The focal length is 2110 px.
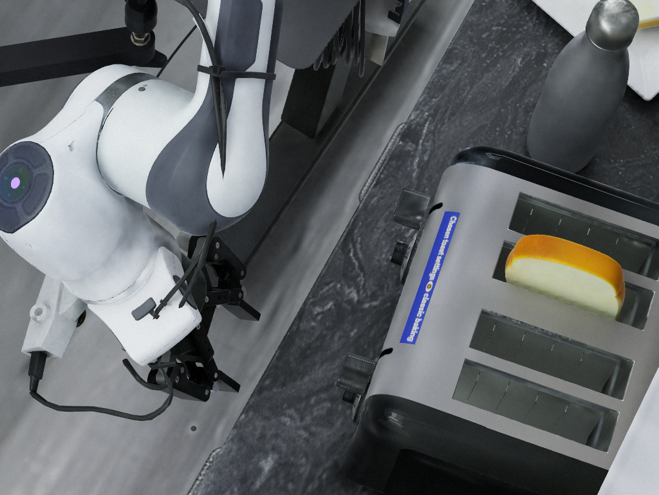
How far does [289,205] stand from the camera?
2.851m

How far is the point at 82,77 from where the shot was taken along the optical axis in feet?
9.755

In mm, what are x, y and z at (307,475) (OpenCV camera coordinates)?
(-20, 203, 1877)

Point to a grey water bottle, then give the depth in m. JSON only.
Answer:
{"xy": [568, 127], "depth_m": 1.914}

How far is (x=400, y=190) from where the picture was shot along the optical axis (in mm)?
1994

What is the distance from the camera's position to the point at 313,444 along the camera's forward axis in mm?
1889

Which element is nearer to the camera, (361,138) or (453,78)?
(453,78)

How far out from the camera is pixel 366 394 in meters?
1.753

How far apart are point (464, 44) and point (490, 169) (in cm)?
29.2

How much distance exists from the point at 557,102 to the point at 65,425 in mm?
1103

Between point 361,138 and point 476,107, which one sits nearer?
point 476,107

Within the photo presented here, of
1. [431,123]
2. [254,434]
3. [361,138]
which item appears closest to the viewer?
[254,434]

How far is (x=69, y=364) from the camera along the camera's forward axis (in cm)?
280.8

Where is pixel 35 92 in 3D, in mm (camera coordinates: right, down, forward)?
(-414, -217, 2958)

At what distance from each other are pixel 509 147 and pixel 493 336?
276 mm

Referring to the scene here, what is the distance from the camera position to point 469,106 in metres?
2.035

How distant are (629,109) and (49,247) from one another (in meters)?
0.684

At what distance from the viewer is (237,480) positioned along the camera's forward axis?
187.0cm
